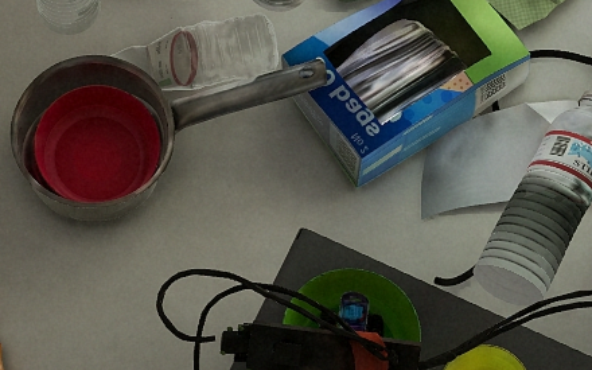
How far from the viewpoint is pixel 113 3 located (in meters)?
2.959

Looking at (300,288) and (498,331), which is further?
(300,288)

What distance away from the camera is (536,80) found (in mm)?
2941

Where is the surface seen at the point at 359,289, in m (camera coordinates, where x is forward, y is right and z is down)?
(2.630, 0.056, 0.091)

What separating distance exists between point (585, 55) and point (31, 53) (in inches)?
21.22

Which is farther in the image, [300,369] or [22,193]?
[22,193]

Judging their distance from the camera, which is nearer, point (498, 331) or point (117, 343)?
point (498, 331)

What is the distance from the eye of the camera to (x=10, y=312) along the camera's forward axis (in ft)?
9.329

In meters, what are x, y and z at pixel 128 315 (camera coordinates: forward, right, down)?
(2.845, -0.158, 0.123)

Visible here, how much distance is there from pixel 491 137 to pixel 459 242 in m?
0.107

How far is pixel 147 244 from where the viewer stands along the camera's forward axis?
2871 mm

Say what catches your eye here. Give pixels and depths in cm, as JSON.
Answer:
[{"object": "bottle", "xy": [526, 248], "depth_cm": 281.2}, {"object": "zip bag box", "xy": [417, 59], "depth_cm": 287.7}]

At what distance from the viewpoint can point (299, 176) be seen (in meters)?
2.899

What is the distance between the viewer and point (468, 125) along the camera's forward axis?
2.907 m

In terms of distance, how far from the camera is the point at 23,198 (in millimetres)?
2884

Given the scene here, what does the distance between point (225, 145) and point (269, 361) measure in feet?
1.805

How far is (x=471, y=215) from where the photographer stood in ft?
9.480

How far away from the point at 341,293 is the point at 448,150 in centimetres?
31.7
